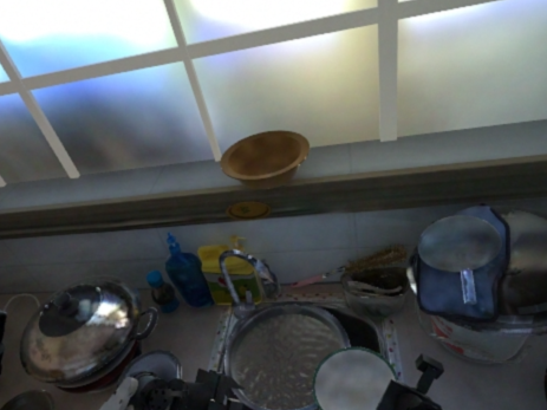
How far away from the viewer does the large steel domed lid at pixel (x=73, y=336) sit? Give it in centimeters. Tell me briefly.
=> Approximately 96.1 cm.
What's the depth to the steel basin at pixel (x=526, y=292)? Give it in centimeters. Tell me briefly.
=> Roughly 74.5 cm.
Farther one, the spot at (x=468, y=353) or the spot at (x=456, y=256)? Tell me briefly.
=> The spot at (x=468, y=353) is farther.
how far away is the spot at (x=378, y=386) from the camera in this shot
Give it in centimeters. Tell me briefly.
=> I'd say 89.4 cm.
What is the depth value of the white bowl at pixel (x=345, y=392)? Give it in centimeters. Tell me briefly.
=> Somewhere near 91.1 cm.
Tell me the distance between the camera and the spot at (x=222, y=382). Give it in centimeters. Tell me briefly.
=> Approximately 73.1 cm.
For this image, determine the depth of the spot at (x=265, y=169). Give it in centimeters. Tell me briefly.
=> 114.1 cm, roughly.
